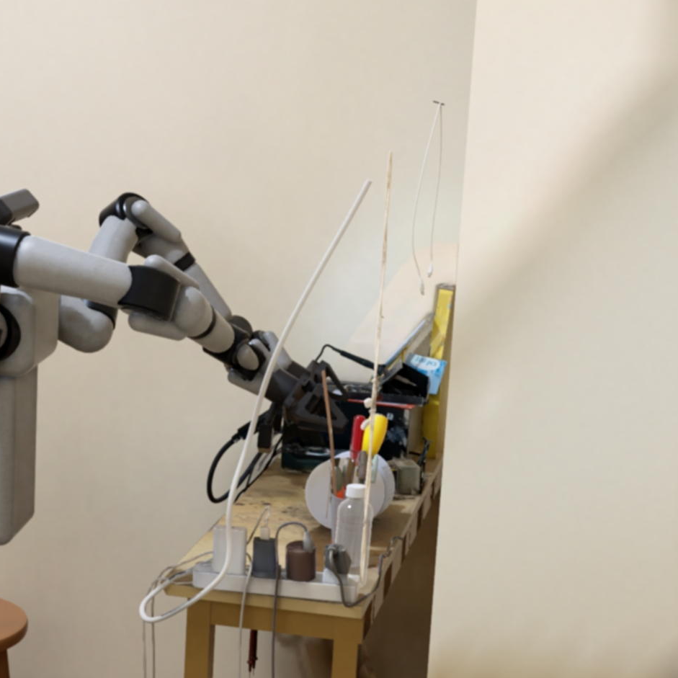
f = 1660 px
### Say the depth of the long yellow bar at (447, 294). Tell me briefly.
Around 11.2 ft.

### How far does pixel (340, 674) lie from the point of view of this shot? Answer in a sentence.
It's roughly 8.4 ft from the lens.

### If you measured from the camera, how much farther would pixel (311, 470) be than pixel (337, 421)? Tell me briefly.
Around 1.7 ft, I think.

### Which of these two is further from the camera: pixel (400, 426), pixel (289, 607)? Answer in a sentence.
It's pixel (400, 426).

